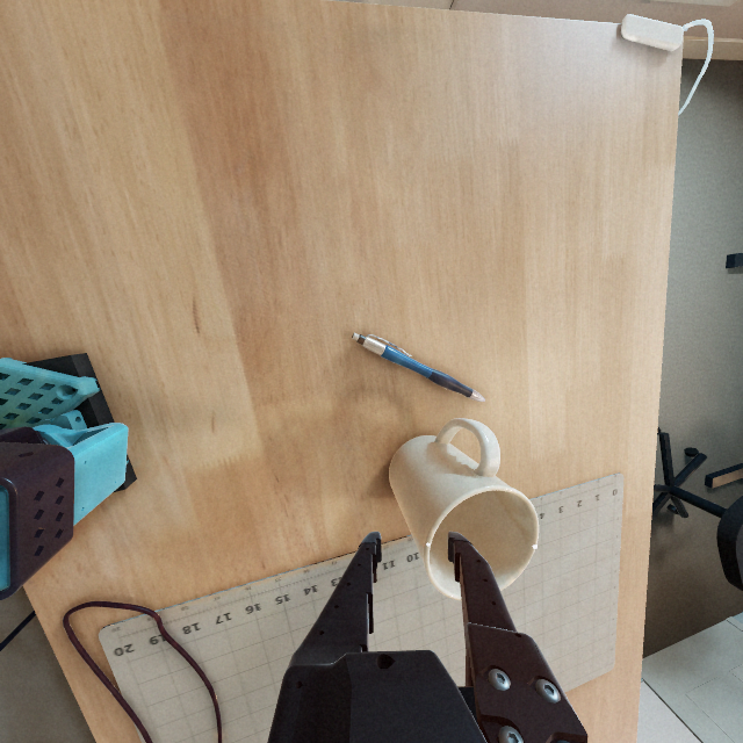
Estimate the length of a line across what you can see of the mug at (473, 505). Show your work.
Real size ≈ 7.2 cm
Endpoints: (412, 536), (512, 487)
Size in pixels = √((512 − 412)² + (536 − 487)²) = 111 px
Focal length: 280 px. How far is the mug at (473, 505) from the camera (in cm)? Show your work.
Depth = focal length × real size ÷ size in pixels = 280 × 7.2 ÷ 111 = 18.2 cm
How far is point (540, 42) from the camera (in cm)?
22.9
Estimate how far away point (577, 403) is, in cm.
30.0
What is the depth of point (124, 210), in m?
0.186
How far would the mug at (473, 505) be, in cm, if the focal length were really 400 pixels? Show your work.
Depth = focal length × real size ÷ size in pixels = 400 × 7.2 ÷ 111 = 25.9 cm
